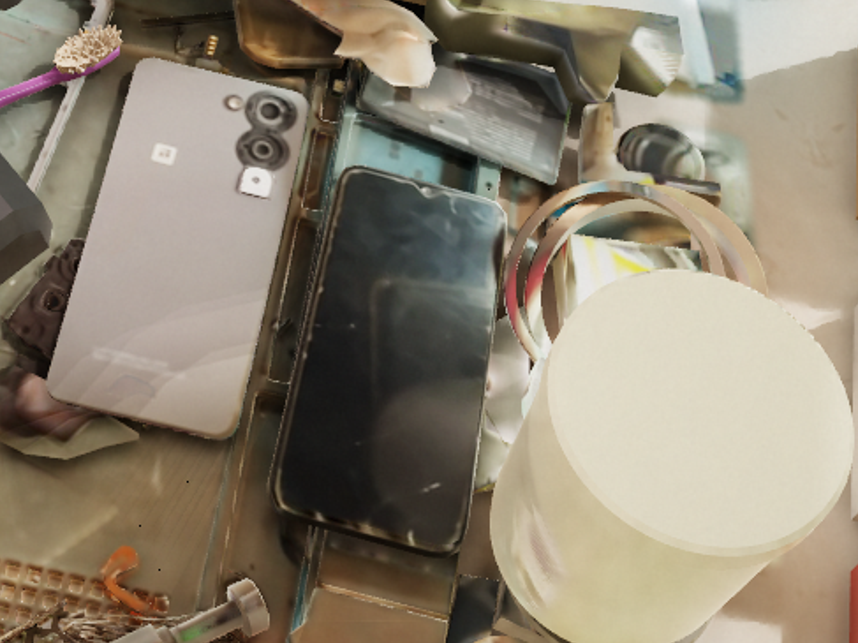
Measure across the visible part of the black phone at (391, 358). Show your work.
Physical size ≈ 7.2 cm
Opposite edges: (299, 338), (488, 381)
Size in pixels = √((488 − 299)² + (381 − 338)²) = 194 px
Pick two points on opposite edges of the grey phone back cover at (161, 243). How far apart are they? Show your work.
Physical size ≈ 7.2 cm
Opposite edges: (90, 226), (272, 270)
Size in pixels = √((272 − 90)² + (270 − 226)²) = 187 px
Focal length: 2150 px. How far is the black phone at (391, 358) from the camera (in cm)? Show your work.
Depth = focal length × physical size ÷ size in pixels = 2150 × 7.2 ÷ 194 = 79.8 cm
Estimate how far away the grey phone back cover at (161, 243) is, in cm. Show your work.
Depth = focal length × physical size ÷ size in pixels = 2150 × 7.2 ÷ 187 = 82.8 cm
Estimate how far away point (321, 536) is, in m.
0.770
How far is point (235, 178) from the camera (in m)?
0.850
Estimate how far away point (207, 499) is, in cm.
78.0
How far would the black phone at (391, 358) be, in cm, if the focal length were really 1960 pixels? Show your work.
Depth = focal length × physical size ÷ size in pixels = 1960 × 7.2 ÷ 194 = 72.7 cm
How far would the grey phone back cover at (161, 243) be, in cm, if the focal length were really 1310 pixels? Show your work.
Depth = focal length × physical size ÷ size in pixels = 1310 × 7.2 ÷ 187 = 50.4 cm
